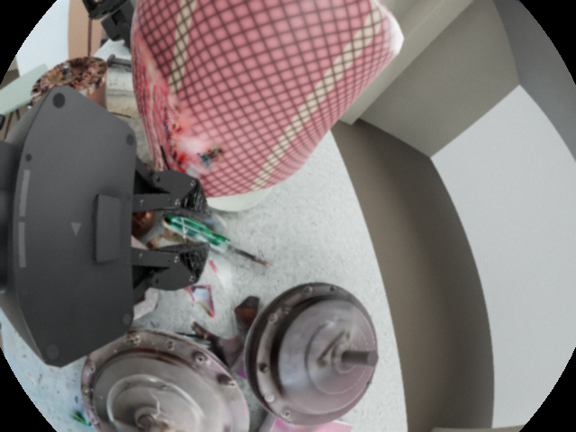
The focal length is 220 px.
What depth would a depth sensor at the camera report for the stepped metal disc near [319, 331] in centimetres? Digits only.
21.3

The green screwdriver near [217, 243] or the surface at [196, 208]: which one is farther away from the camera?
green screwdriver near [217, 243]

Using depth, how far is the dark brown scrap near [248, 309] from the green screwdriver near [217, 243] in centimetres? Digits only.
9.8

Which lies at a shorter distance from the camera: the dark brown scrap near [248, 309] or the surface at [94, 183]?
surface at [94, 183]

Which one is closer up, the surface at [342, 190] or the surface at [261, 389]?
surface at [261, 389]

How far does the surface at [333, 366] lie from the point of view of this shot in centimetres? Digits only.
19.3

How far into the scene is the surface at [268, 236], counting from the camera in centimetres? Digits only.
34.8

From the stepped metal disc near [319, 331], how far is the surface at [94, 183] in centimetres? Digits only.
23.4

